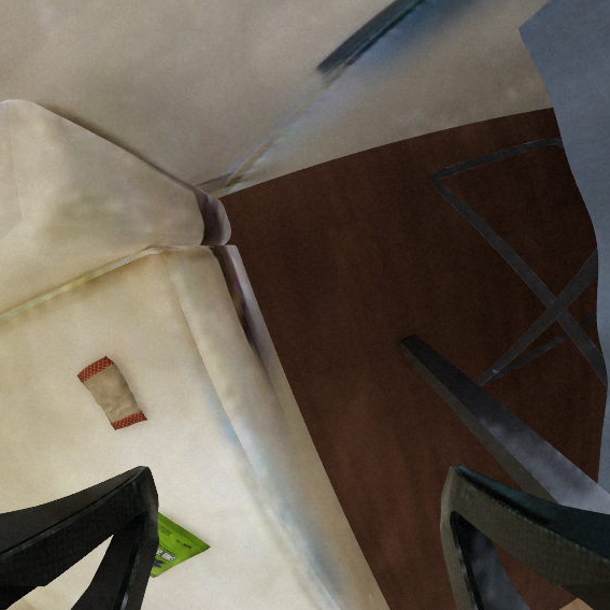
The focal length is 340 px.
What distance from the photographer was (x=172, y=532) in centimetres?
33.7

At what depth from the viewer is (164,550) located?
33.1 centimetres

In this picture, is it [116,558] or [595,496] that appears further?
[595,496]

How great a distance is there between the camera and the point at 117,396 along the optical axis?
29.7 cm

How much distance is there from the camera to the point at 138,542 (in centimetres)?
6.4

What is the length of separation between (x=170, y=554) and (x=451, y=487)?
426 millimetres

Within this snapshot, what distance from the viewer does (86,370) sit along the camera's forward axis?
29.8 centimetres

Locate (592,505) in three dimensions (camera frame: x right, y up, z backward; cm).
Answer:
(25.0, -18.6, -19.3)

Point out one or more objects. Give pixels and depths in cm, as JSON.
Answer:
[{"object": "small beige snack packet", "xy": [102, 372], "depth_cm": 29.7}]

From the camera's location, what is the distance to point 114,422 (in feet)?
1.033

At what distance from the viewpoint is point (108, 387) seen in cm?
29.5

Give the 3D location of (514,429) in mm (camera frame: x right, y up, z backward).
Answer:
(252, -157, -347)

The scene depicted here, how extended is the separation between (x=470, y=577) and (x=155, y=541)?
7.6 centimetres

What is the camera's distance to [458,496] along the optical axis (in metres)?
0.068

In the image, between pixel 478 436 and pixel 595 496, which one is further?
pixel 478 436

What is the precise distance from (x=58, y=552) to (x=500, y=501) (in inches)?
3.12

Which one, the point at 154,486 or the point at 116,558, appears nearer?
the point at 116,558

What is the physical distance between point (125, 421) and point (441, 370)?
0.499 meters
